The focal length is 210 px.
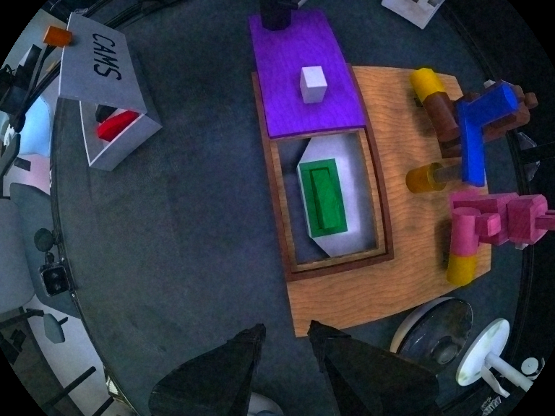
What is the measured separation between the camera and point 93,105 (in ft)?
0.645

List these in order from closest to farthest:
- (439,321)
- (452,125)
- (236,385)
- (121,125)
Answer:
1. (236,385)
2. (452,125)
3. (439,321)
4. (121,125)

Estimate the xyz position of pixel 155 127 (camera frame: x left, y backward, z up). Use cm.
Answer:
(13.2, -19.3, 8.7)

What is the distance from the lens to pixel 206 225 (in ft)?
0.654

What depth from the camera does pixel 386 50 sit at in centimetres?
19.4

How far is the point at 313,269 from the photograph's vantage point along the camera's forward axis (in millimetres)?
147

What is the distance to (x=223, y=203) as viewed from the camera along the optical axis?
0.653 ft

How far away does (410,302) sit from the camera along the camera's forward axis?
14.6 centimetres

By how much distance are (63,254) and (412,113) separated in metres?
0.482

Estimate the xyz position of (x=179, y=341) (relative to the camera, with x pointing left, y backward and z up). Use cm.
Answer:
(11.6, -20.0, -15.9)

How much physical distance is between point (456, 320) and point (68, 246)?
1.674ft

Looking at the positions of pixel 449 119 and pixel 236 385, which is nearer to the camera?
pixel 236 385

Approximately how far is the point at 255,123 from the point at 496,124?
20.8 centimetres

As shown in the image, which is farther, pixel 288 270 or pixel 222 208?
pixel 222 208

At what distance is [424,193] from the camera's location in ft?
0.481

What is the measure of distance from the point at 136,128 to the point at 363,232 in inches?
9.51

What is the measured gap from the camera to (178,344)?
200 mm
